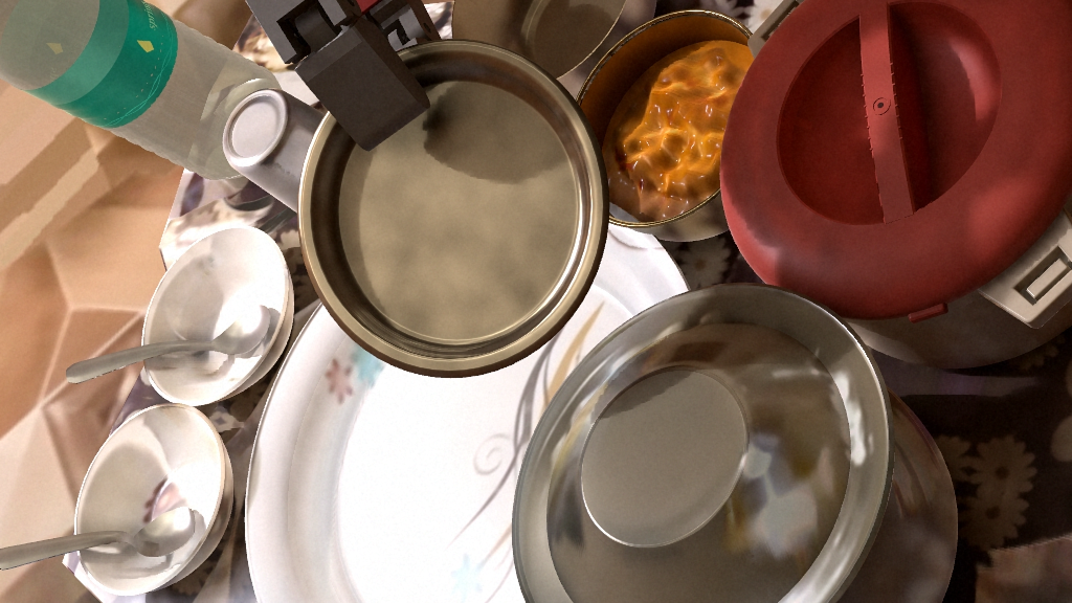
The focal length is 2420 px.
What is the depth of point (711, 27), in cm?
126.5
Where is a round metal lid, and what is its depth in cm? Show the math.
Position in the image: (431, 260)
Edge pixels: (331, 317), (578, 104)
Size in the image = √((578 - 331)² + (317 - 104)²) = 326 px
True size ≈ 15.0 cm
Distance from the camera = focal length × true size / size in the image = 2420 × 15.0 / 326 = 111.3 cm
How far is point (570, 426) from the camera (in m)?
1.118
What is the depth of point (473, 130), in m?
1.079
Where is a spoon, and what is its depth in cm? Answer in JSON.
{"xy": [153, 536], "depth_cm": 140.6}
